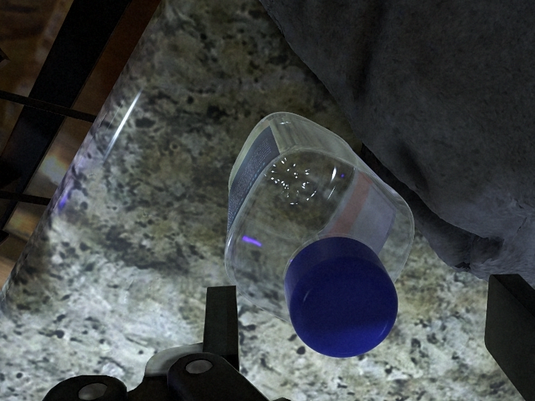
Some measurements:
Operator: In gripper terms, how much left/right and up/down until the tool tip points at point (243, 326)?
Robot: To face point (243, 326) head-on, the hand should translate 30 mm to the left and 99 mm down.
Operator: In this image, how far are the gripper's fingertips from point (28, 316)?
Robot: Measured at the fingertips, my distance to point (28, 316) is 254 mm.
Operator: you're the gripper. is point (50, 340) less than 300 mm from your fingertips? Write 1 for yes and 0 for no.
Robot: 1
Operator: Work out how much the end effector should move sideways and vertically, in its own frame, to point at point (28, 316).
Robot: Aligning the claw with point (28, 316) in the end effector's frame takes 155 mm to the left and 90 mm down.
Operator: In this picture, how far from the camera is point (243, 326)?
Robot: The camera is separated from point (243, 326) by 364 mm.
